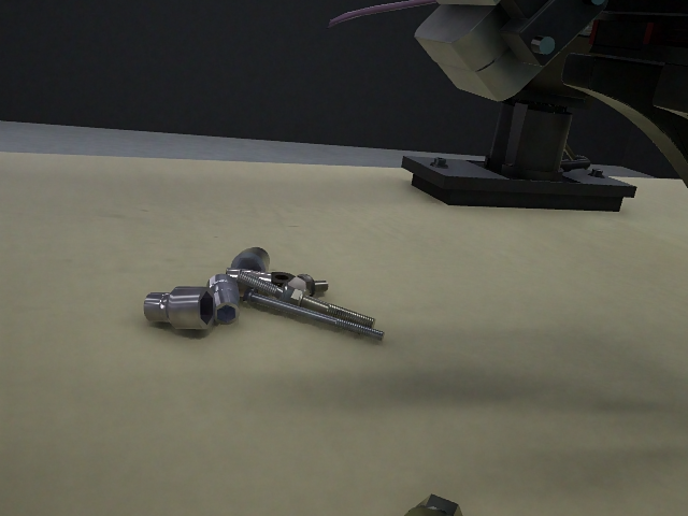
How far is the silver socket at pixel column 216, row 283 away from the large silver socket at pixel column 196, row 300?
0.029 metres
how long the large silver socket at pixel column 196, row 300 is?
0.028 metres
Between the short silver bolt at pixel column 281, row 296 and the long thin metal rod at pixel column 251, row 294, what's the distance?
0.014 metres
